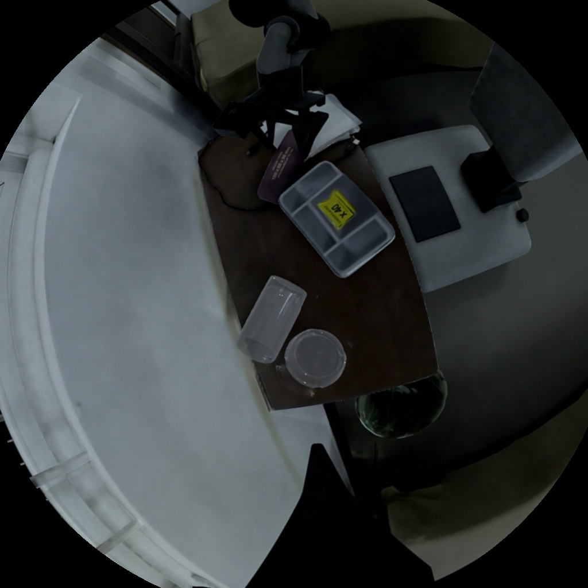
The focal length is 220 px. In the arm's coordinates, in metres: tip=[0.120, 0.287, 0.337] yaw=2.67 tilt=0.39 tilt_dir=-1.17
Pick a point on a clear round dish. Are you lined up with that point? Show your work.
Clear round dish: at (324, 364)
Spot straight below the gripper: (351, 330)
Offset right in the picture: about -0.041 m
Offset up in the picture: about -0.059 m
Picture right, in the arm's axes = (cos(yaw), sin(yaw)) = (cos(2.67), sin(2.67)) = (-0.891, 0.454)
Picture up, in the arm's axes = (-sin(yaw), cos(yaw)) = (-0.454, -0.891)
Move = offset right * picture right + offset up * picture up = -0.041 * (-0.891, 0.454) + (-0.059) * (-0.454, -0.891) = (0.063, 0.034) m
Goal = tip + move = (0.120, 0.287) + (0.063, 0.034) = (0.183, 0.321) m
Length of the move = sqrt(0.063^2 + 0.034^2) = 0.072 m
Lined up (within 0.02 m)? 0.072 >= 0.02, so no
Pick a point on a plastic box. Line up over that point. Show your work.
Plastic box: at (317, 214)
Spot straight below the gripper: (351, 330)
Offset right in the picture: about -0.038 m
Offset up in the picture: about 0.161 m
Picture right, in the arm's axes = (cos(yaw), sin(yaw)) = (cos(2.67), sin(2.67)) = (-0.891, 0.454)
Picture up, in the arm's axes = (-sin(yaw), cos(yaw)) = (-0.454, -0.891)
Move = offset right * picture right + offset up * picture up = -0.038 * (-0.891, 0.454) + 0.161 * (-0.454, -0.891) = (-0.039, -0.161) m
Goal = tip + move = (0.120, 0.287) + (-0.039, -0.161) = (0.081, 0.126) m
Length of the move = sqrt((-0.039)^2 + (-0.161)^2) = 0.166 m
Lined up before the move (within 0.02 m)? 0.166 >= 0.02, so no
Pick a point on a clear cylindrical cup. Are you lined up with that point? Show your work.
Clear cylindrical cup: at (263, 347)
Spot straight below the gripper: (351, 330)
Offset right in the picture: about -0.120 m
Offset up in the picture: about -0.020 m
Picture right, in the arm's axes = (cos(yaw), sin(yaw)) = (cos(2.67), sin(2.67)) = (-0.891, 0.454)
Picture up, in the arm's axes = (-sin(yaw), cos(yaw)) = (-0.454, -0.891)
Move = offset right * picture right + offset up * picture up = -0.120 * (-0.891, 0.454) + (-0.020) * (-0.454, -0.891) = (0.116, -0.037) m
Goal = tip + move = (0.120, 0.287) + (0.116, -0.037) = (0.236, 0.250) m
Length of the move = sqrt(0.116^2 + (-0.037)^2) = 0.122 m
Lined up (within 0.02 m)? 0.122 >= 0.02, so no
